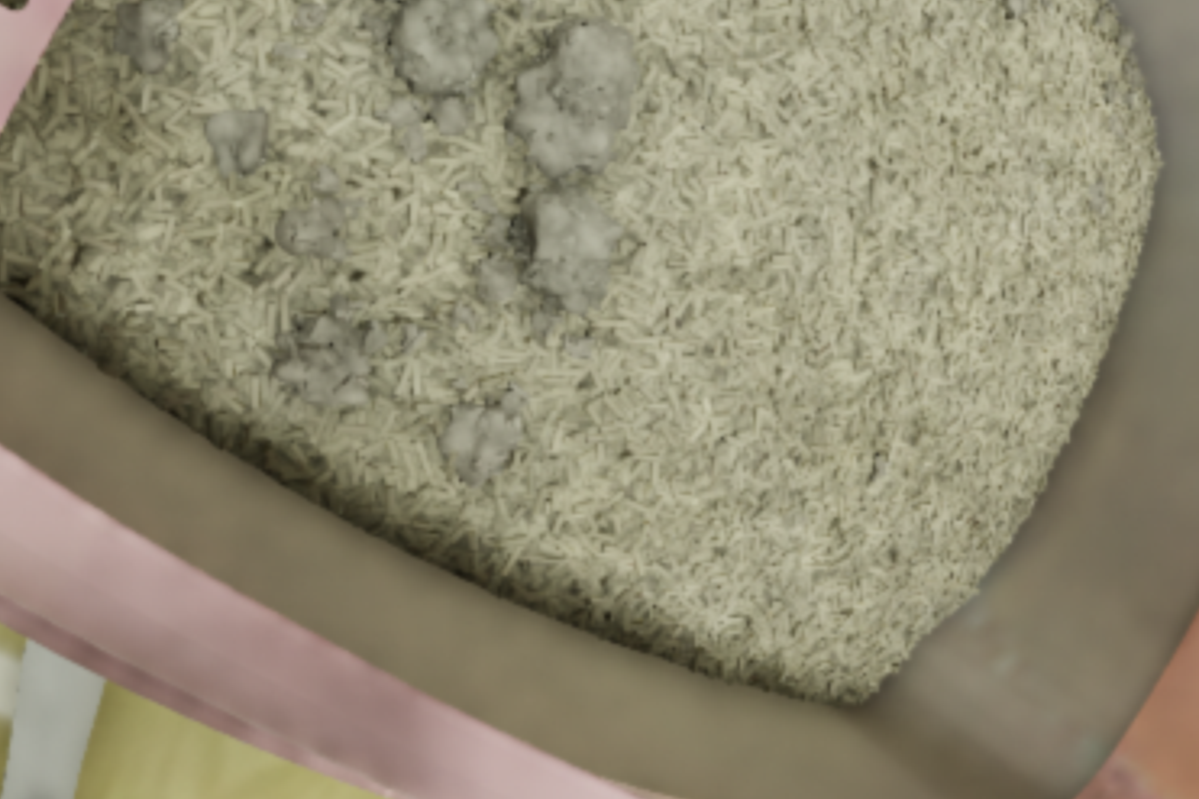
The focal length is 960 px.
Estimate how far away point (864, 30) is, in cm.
26.1
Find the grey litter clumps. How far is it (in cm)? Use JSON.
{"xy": [586, 108], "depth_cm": 21.4}
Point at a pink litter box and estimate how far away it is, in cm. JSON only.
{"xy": [977, 777], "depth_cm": 25.6}
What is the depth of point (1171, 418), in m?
0.29
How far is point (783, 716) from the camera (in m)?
0.27
